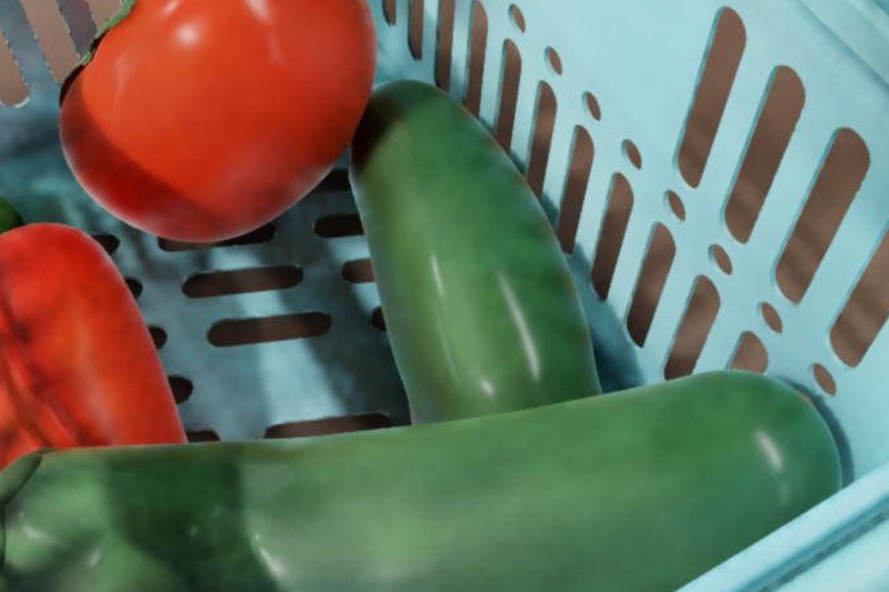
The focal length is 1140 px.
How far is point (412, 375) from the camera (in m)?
0.271
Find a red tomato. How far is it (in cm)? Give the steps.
Position in the image: (263, 26)
Edge pixels: (118, 11), (339, 159)
Size in pixels = sqrt((339 - 118)^2 + (159 - 11)^2) = 266 px
Physical size: about 6.3 cm
Depth = focal length * physical size / size in pixels = 1140 * 6.3 / 266 = 27.0 cm
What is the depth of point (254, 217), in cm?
29.5
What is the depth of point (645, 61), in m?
0.238
